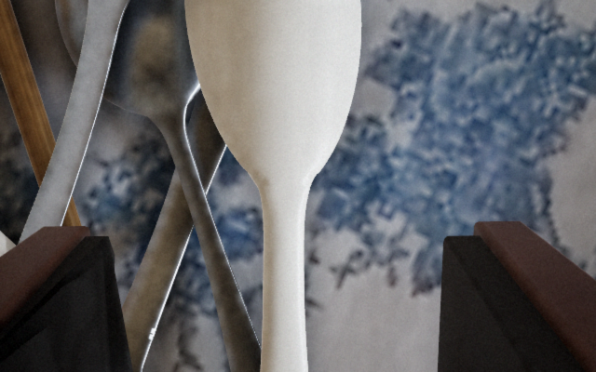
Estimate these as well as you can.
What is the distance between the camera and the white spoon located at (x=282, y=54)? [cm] 11.1 cm
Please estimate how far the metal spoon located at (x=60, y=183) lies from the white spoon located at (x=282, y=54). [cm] 4.9 cm
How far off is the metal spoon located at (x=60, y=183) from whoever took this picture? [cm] 12.3 cm
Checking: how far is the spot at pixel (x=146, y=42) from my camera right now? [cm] 12.6 cm
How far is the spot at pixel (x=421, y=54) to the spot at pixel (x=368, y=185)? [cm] 3.0 cm
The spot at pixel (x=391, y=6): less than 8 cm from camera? no
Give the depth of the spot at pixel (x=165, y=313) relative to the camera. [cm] 13.9 cm
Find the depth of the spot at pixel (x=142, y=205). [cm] 13.8 cm
